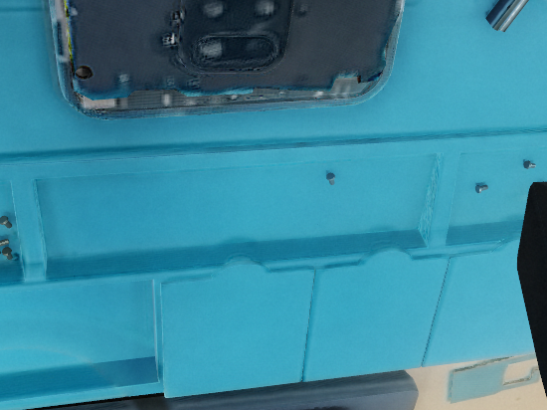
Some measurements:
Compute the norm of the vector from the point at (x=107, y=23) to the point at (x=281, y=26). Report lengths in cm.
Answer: 3.5 centimeters.
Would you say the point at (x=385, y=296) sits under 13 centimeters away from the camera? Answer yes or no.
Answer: No.
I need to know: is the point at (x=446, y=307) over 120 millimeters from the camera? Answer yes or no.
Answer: Yes.
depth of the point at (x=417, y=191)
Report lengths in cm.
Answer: 21.5 centimeters.
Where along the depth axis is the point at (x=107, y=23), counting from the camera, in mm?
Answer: 151 millimeters.
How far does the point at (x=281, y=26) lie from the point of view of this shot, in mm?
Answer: 158 millimeters.
